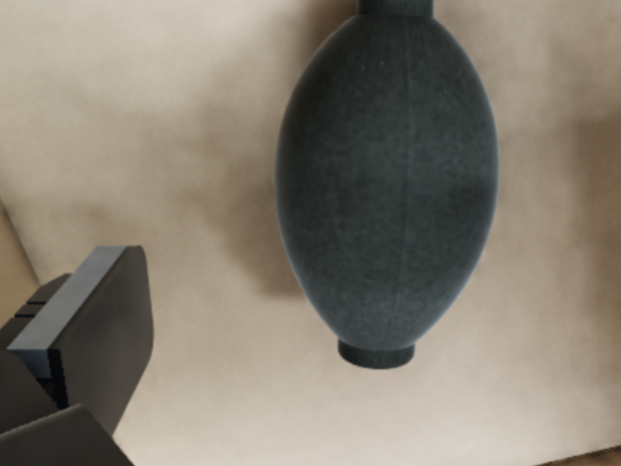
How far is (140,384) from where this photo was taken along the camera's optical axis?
0.228 m

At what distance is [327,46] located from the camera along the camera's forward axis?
15.4 centimetres

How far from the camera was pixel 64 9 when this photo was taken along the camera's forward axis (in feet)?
0.610

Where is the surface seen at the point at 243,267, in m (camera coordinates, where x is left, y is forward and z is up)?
(0.020, 0.211, -0.010)

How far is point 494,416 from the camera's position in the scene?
0.225 m

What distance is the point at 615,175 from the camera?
0.635ft

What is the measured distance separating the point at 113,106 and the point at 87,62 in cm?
1.3

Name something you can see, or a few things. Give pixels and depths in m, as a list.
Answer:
- black air blower (374, 88): 0.143 m

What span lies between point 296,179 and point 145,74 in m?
0.065

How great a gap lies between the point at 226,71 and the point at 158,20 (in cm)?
2.1

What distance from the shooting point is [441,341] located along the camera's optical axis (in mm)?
216

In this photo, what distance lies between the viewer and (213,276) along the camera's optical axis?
212mm

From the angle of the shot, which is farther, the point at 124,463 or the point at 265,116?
the point at 265,116

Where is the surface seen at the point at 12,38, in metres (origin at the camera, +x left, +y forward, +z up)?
(0.079, 0.190, 0.052)

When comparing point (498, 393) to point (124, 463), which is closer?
point (124, 463)

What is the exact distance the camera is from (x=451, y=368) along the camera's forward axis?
0.220m

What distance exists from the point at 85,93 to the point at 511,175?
12.0 cm

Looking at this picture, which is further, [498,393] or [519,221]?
[498,393]
